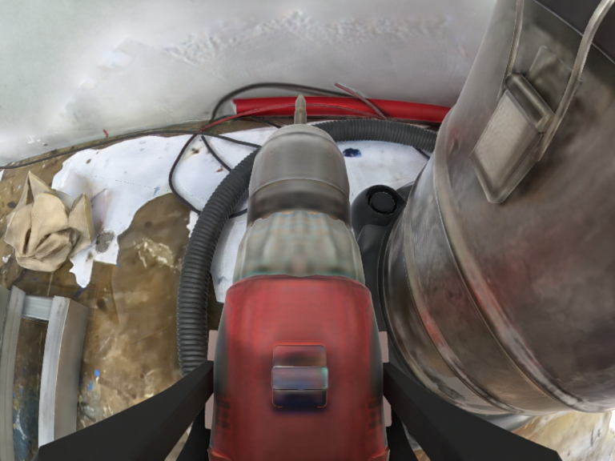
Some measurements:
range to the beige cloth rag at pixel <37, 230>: 332mm
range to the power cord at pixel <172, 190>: 459mm
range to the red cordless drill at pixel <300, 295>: 80mm
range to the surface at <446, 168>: 167mm
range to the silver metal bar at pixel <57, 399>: 243mm
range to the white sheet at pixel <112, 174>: 487mm
